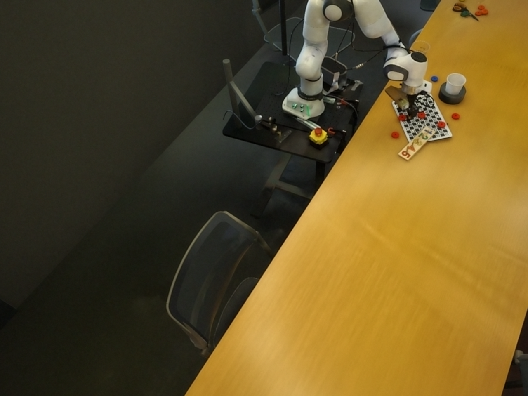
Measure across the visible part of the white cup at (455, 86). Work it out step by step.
Real span ~ 10.5 cm
Endpoints: (454, 94), (457, 73)
Span in the image = sqrt((457 - 454)**2 + (94 - 73)**2) = 21 px
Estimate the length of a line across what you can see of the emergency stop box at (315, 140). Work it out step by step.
Real span ~ 10.6 cm
Endpoints: (310, 145), (325, 132)
Span in the image = sqrt((325 - 310)**2 + (145 - 132)**2) = 20 px
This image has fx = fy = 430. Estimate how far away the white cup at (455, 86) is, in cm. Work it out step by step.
Distance from the camera = focal length * real span / span in the image = 430 * 10.5 / 21 = 215.0 cm
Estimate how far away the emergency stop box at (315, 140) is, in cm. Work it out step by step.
Distance from the camera = focal length * real span / span in the image = 430 * 10.6 / 20 = 227.9 cm
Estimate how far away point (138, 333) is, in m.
2.685
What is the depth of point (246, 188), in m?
3.240
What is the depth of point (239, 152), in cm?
344.7
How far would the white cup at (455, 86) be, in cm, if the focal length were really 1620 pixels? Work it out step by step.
Distance from the camera = focal length * real span / span in the image = 1620 * 10.5 / 21 = 810.0 cm
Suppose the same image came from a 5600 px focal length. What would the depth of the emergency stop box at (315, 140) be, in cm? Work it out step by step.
Distance from the camera = focal length * real span / span in the image = 5600 * 10.6 / 20 = 2968.0 cm
